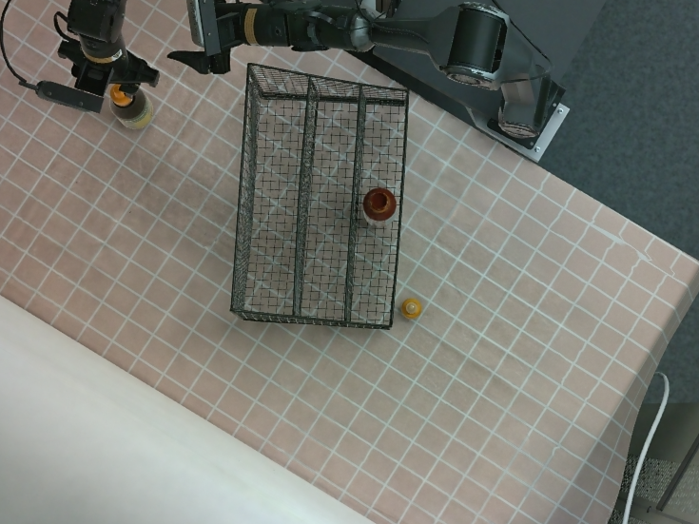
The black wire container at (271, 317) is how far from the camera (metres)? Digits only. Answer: 2.30
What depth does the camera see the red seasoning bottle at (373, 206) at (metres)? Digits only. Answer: 2.29
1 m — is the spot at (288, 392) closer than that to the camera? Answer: No.
